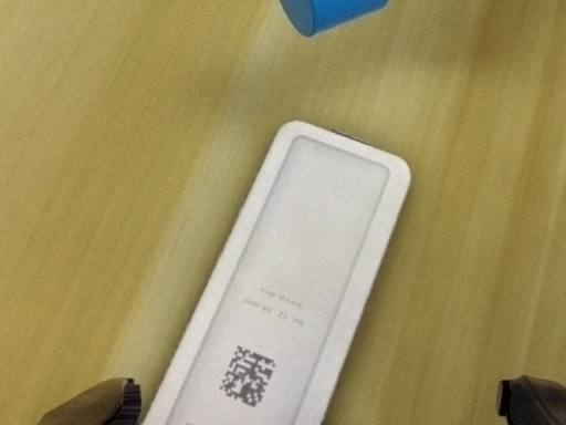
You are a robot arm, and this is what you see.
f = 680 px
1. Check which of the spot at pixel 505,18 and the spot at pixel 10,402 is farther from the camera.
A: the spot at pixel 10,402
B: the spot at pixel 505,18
B
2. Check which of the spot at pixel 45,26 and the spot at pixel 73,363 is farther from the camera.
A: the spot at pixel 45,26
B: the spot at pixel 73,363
A
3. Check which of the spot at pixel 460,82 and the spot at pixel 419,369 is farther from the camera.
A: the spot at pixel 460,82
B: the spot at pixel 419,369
A
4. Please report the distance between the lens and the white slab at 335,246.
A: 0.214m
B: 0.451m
A
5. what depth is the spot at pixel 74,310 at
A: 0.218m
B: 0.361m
A
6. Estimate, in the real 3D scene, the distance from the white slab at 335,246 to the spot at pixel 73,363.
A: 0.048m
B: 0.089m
B
